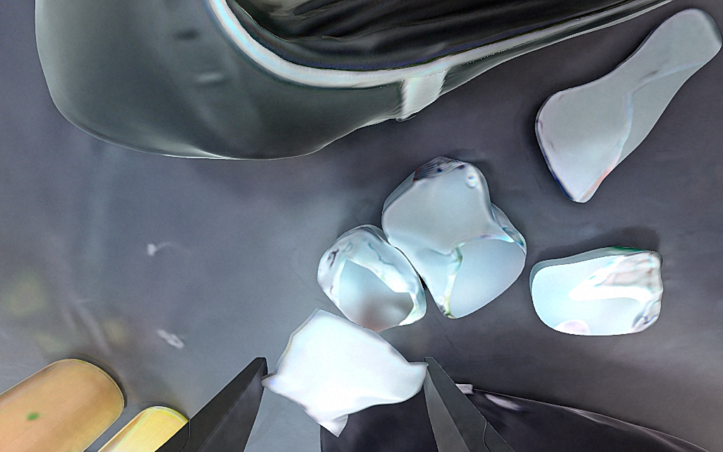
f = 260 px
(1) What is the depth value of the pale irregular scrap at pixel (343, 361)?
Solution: Maybe 105 mm.
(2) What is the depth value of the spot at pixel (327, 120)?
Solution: Maybe 105 mm.
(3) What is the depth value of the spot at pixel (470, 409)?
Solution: Maybe 89 mm.
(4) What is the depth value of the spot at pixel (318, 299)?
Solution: Maybe 200 mm.
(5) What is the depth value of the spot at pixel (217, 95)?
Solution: Maybe 96 mm.
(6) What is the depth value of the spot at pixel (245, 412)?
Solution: Maybe 99 mm.
